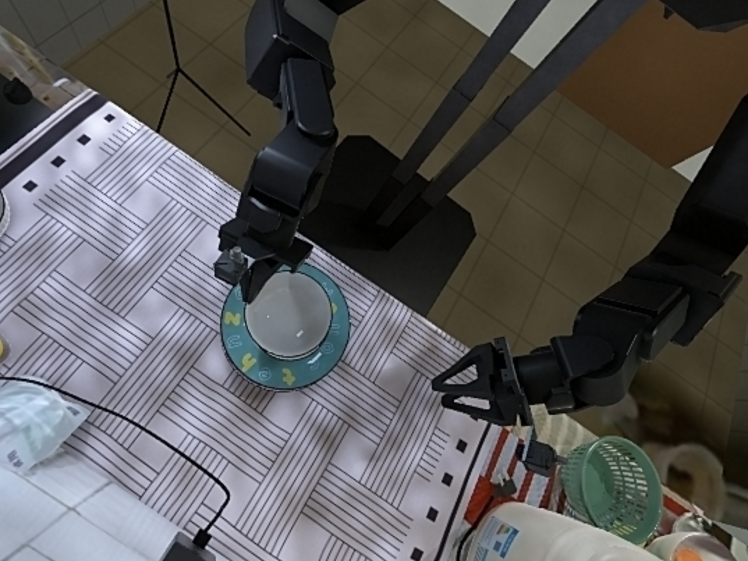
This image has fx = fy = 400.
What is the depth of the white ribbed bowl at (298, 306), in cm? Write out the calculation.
Physical span ≈ 11.7 cm
Opposite edges: (257, 345), (322, 286)
Span in pixels = √((322 - 257)² + (345 - 286)²) = 88 px
Distance from the camera = focal length × physical span / span in pixels = 400 × 11.7 / 88 = 53.2 cm
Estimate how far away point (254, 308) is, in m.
0.547
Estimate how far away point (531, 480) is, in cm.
66.7
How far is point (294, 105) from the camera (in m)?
0.456
